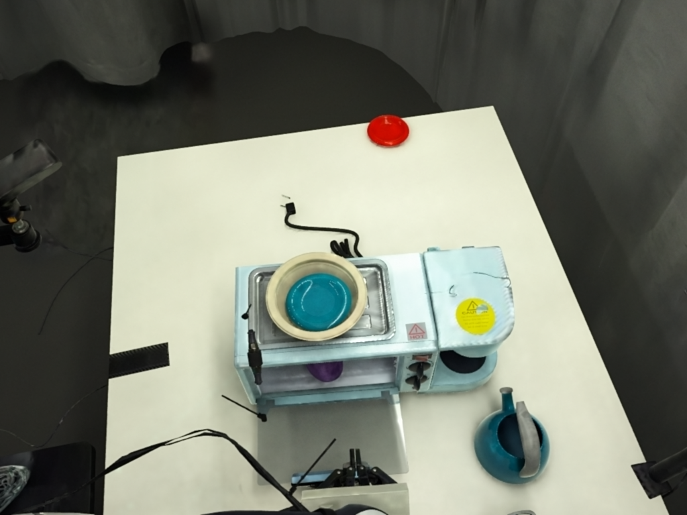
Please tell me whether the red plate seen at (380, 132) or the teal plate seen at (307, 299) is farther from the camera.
The red plate.
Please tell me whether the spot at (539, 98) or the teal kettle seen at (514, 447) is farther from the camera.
The spot at (539, 98).
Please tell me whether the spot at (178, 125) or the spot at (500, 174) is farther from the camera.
The spot at (178, 125).
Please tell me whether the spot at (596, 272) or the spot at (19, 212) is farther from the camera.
The spot at (596, 272).
